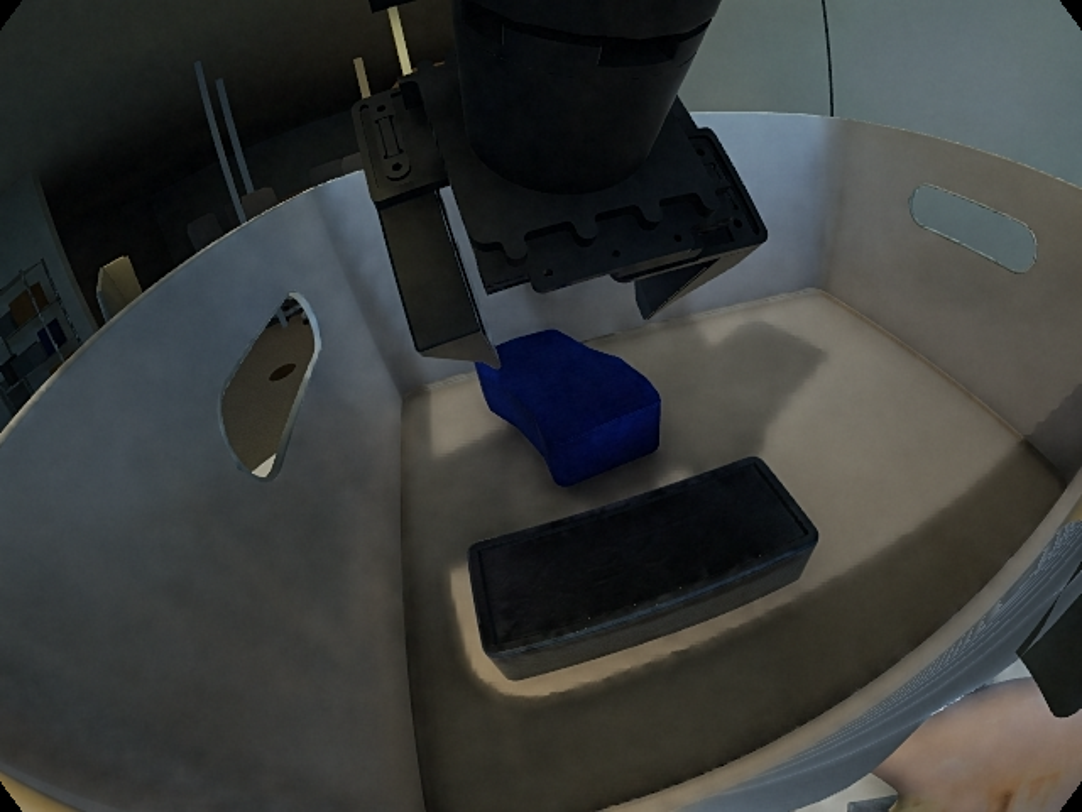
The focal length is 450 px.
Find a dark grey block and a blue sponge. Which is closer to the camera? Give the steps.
Dark grey block: pixel (668, 581), depth ≈ 14.1 cm
Blue sponge: pixel (563, 384), depth ≈ 23.6 cm
Depths: 14.1 < 23.6
Answer: dark grey block
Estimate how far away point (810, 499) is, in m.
0.184
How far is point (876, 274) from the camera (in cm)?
26.9
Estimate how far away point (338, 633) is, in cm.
11.5
